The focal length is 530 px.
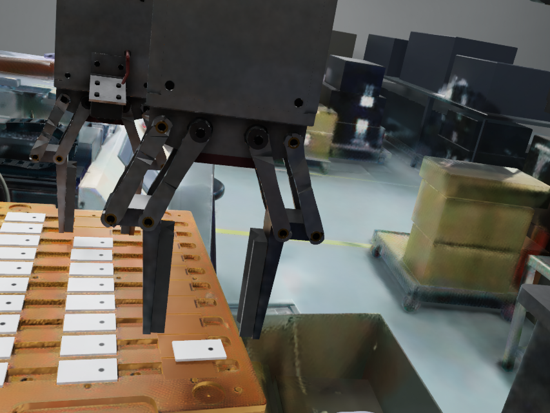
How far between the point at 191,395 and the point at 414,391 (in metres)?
0.907

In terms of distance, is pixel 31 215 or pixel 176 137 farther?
pixel 31 215

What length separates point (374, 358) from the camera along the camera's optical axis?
4.354ft

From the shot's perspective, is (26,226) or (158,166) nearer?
(158,166)

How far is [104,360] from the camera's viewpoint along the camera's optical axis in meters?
0.338

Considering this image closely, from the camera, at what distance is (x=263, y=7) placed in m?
0.235

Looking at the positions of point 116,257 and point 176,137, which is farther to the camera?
point 116,257

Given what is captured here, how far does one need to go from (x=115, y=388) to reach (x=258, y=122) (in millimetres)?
184

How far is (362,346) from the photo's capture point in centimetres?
135.4

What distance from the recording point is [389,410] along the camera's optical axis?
1222 millimetres

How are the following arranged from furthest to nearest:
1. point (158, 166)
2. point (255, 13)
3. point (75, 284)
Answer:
1. point (158, 166)
2. point (75, 284)
3. point (255, 13)

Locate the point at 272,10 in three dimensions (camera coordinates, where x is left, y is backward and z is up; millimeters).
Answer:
(1, -236, 88)

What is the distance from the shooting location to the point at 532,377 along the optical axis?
1.519 ft

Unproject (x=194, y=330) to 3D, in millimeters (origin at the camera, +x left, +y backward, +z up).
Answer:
(60, -389, -92)

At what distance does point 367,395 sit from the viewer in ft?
4.234

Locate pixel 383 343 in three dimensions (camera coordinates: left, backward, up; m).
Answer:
(-0.264, -1.288, -0.334)

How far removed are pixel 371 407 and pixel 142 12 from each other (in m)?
1.097

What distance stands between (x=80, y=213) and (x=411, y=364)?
33.13 inches

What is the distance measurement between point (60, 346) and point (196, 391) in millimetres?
97

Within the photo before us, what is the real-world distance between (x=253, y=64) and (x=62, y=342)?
0.750ft

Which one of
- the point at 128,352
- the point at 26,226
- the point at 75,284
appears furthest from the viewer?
the point at 26,226

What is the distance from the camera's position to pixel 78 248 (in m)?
0.480

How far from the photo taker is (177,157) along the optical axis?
25.7cm
